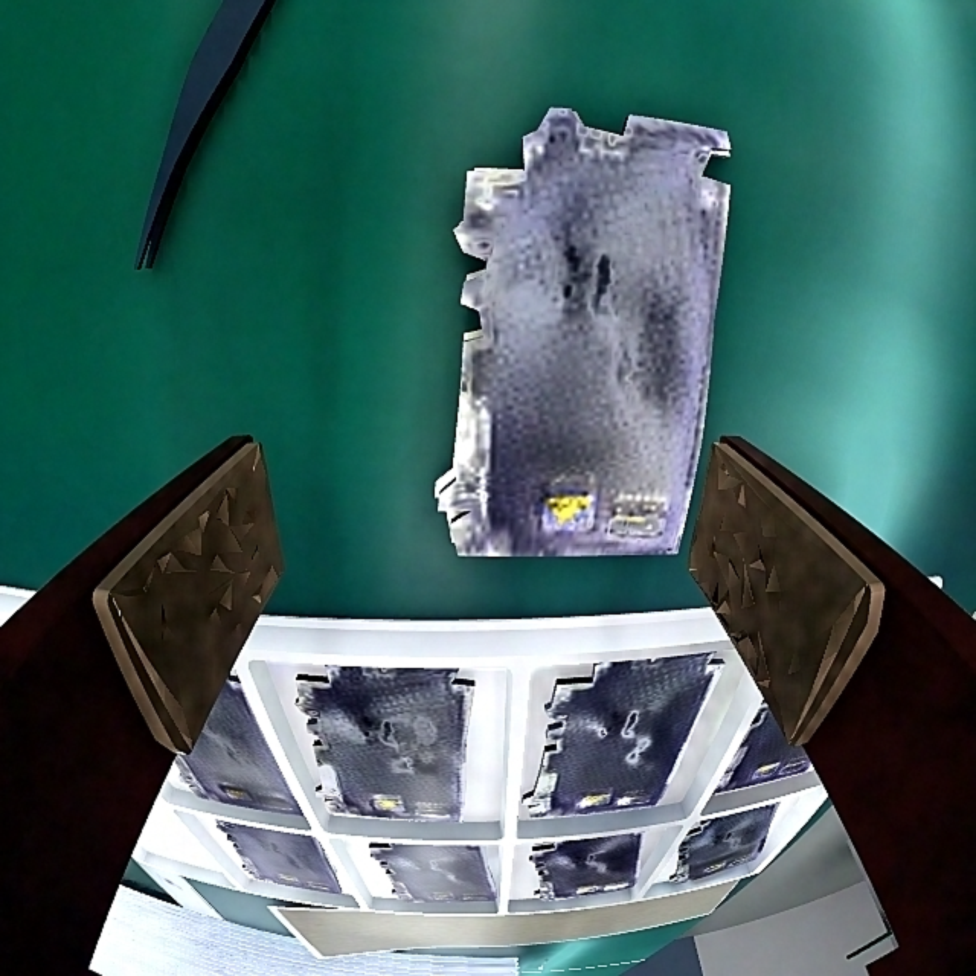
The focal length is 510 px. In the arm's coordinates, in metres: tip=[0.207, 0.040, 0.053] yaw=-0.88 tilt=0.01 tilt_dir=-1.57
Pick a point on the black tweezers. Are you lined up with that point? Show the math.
Black tweezers: at (234, 46)
Going straight down, the gripper lands at: (484, 439)
Error right in the picture ≈ -0.052 m
Error up in the picture ≈ 0.087 m
Picture right, in the arm's axes = (cos(yaw), sin(yaw)) = (cos(-0.88), sin(-0.88)) = (0.637, -0.771)
Picture up, in the arm's axes = (-sin(yaw), cos(yaw)) = (0.771, 0.637)
Move = error right × picture right + error up × picture up = -0.052 × (0.637, -0.771) + 0.087 × (0.771, 0.637) = (0.034, 0.096) m
New position = tip + move = (0.207, 0.040) + (0.034, 0.096) = (0.241, 0.136) m
Distance to move = √(0.034² + 0.096²) = 0.102 m
Lined up (within 0.02 m)? 0.102 ≥ 0.02, so no
